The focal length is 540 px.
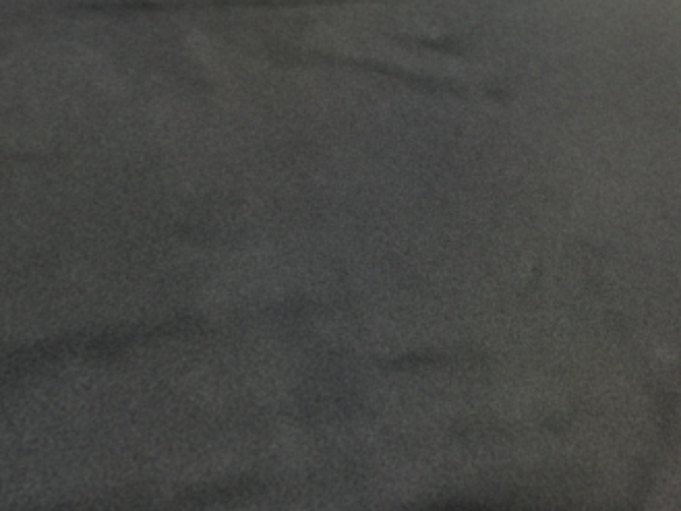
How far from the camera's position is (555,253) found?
11.53 inches

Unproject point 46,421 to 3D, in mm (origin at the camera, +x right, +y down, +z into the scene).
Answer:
(-114, 73, 261)

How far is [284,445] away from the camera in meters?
0.24

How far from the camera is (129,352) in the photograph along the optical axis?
278mm

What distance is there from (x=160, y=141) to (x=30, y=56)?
0.11m

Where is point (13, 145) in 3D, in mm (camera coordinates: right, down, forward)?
(-165, -55, 367)

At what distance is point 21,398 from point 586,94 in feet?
1.25

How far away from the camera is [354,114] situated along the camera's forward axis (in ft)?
1.23

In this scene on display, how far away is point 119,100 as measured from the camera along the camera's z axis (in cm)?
38.9

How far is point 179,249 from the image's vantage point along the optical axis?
0.31 meters

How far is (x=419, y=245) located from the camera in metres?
0.30

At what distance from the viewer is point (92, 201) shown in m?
0.34

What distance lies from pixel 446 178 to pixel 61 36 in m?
0.27

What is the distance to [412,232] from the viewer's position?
0.31 meters

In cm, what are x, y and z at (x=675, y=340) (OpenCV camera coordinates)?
(18.4, 4.6, 25.1)
